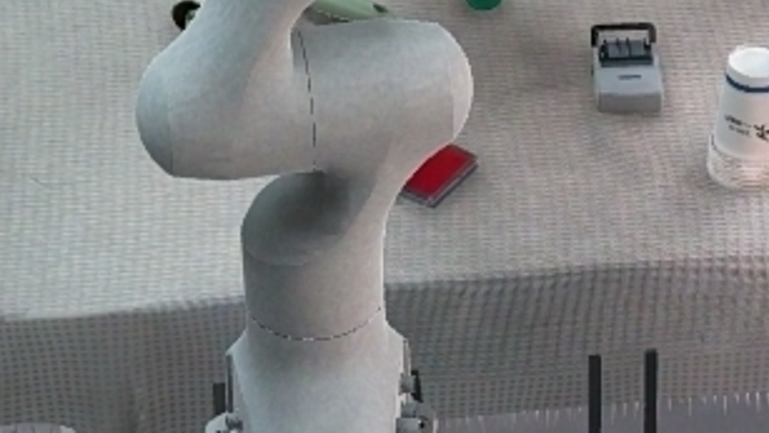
- Where along the depth axis is the grey roller stamp at pixel (632, 76), counting from the camera?
(A) 3.4 m
(B) 7.4 m
- A
- depth of the paper cup at pixel (755, 78)
(A) 3.3 m
(B) 1.6 m
(C) 0.8 m
- A
- Would a 0.1 m slot accommodate the grey roller stamp at pixel (632, 76) widthwise?
(A) No
(B) Yes
- B
